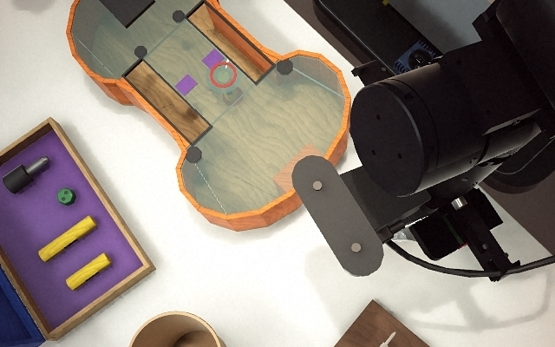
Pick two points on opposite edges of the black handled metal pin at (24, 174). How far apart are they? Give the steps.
Actual span ≈ 4.4 cm
Edge pixels: (6, 187), (48, 158)
Span in pixels = sqrt((48 - 6)^2 + (187 - 158)^2) = 51 px
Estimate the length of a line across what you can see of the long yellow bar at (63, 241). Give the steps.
Actual span ≈ 5.5 cm
Edge pixels: (40, 258), (94, 219)
Span in pixels = sqrt((94 - 40)^2 + (258 - 219)^2) = 67 px
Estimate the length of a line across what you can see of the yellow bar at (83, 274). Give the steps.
Actual span ≈ 4.1 cm
Edge pixels: (68, 286), (109, 257)
Span in pixels = sqrt((109 - 68)^2 + (286 - 257)^2) = 50 px
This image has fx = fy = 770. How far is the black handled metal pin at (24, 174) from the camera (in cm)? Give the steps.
Distance = focal length * actual span / span in pixels = 770 * 4.4 / 51 = 66.4 cm
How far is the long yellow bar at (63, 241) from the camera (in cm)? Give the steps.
Distance = focal length * actual span / span in pixels = 770 * 5.5 / 67 = 63.2 cm
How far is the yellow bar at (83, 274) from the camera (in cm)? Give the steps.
Distance = focal length * actual span / span in pixels = 770 * 4.1 / 50 = 63.1 cm
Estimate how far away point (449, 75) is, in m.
0.39
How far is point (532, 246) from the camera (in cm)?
63.4
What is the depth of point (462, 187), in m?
0.48
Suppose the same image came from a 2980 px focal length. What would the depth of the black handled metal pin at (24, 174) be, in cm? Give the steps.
Distance = focal length * actual span / span in pixels = 2980 * 4.4 / 51 = 257.1 cm
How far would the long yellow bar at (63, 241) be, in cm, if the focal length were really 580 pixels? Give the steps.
Distance = focal length * actual span / span in pixels = 580 * 5.5 / 67 = 47.6 cm
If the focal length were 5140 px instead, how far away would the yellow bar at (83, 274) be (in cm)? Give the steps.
Distance = focal length * actual span / span in pixels = 5140 * 4.1 / 50 = 421.5 cm
